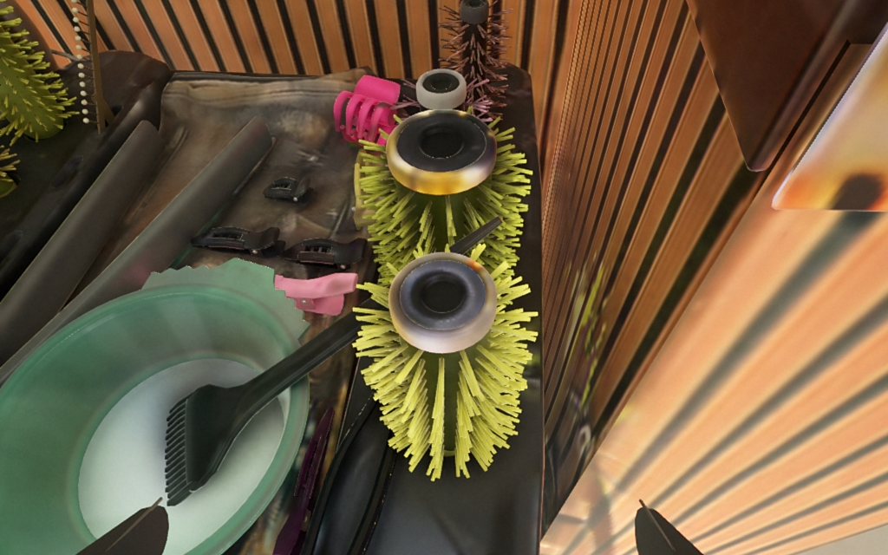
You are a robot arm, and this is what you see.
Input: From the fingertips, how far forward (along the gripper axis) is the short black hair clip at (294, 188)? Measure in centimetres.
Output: 28.2 centimeters
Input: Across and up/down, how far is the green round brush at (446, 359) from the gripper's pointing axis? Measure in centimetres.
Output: 0.7 centimeters right; 1.4 centimeters down
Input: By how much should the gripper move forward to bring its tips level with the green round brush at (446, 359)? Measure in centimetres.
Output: 7.1 centimeters
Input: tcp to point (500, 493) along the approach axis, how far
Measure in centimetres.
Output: 10.9 centimeters
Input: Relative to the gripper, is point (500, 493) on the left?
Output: No
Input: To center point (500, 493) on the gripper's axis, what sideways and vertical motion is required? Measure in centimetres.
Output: 2.9 centimeters right; 9.2 centimeters down
